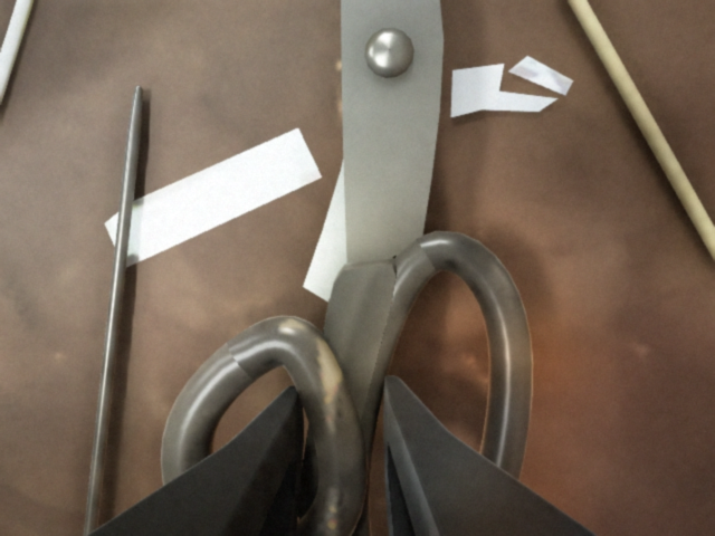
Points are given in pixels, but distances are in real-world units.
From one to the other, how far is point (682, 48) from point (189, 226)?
0.486ft

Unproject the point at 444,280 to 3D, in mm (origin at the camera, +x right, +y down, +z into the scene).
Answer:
(25, 4, 150)

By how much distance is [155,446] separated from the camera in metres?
0.152

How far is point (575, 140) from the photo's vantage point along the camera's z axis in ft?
0.485

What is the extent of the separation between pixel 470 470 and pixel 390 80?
7.9 cm

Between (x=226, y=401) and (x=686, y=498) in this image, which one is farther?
(x=686, y=498)

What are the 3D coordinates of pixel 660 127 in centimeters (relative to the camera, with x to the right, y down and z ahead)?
(8.6, -4.0, 14.8)

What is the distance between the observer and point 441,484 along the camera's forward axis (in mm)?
62

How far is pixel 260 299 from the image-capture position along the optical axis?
0.150m

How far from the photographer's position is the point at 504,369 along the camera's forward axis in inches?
4.30

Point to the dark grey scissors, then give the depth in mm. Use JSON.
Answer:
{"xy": [392, 152], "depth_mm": 110}

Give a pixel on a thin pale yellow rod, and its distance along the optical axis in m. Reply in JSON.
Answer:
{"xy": [590, 19], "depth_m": 0.141}

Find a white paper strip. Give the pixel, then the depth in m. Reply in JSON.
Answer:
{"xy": [231, 189], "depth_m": 0.148}

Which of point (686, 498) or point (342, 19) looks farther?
point (686, 498)

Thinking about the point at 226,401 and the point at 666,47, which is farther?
the point at 666,47

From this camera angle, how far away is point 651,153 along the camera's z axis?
0.148 m

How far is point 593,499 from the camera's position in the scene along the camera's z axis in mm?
153

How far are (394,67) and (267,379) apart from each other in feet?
0.302

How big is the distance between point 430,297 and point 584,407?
0.182ft

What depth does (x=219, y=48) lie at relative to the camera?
14.6 centimetres
